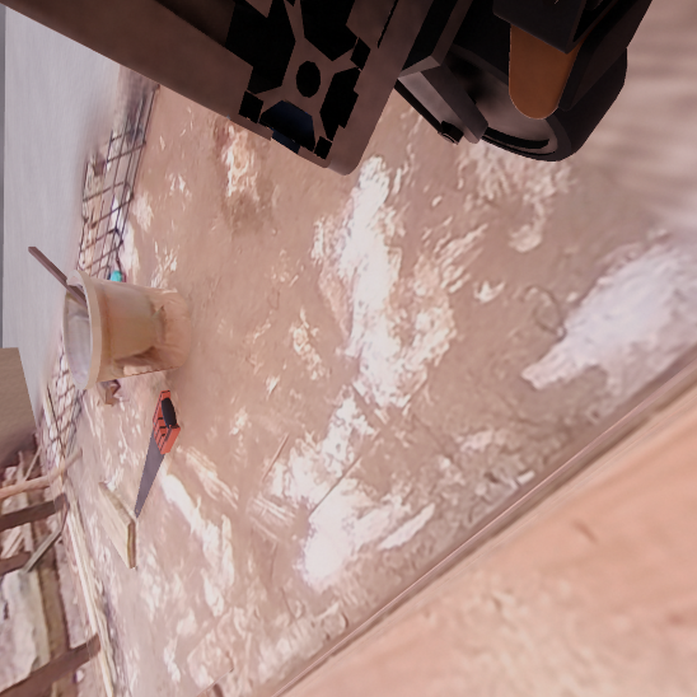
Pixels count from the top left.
Report the point-to-point distance between the pale wooden offcut near x=125, y=522 and the beige bucket near x=112, y=344. Use a full sentence. The actual distance between the pale wooden offcut near x=125, y=522 and the beige bucket near x=112, y=344 is close to 0.727 m.
Report the point-to-point distance between pixel x=692, y=495 and pixel x=695, y=543. Use a full sentence. The actual distance between pixel x=692, y=495 and pixel x=695, y=543 is close to 0.022 m.
Report the point-to-point distance between pixel x=686, y=447 and pixel x=519, y=532. Use a full sentence. The actual distance between pixel x=686, y=447 and pixel x=519, y=532 is close to 0.095 m.
Report the point-to-point distance between pixel x=566, y=569 and pixel x=593, y=620. Use a full sentence. The actual distance between pixel x=566, y=569 and pixel x=593, y=620 is close to 0.025 m.
What's the camera's distance to the pale wooden offcut near x=125, y=522? Use a full sentence. The distance between the camera and the pale wooden offcut near x=125, y=522 comes out to 1.071 m.
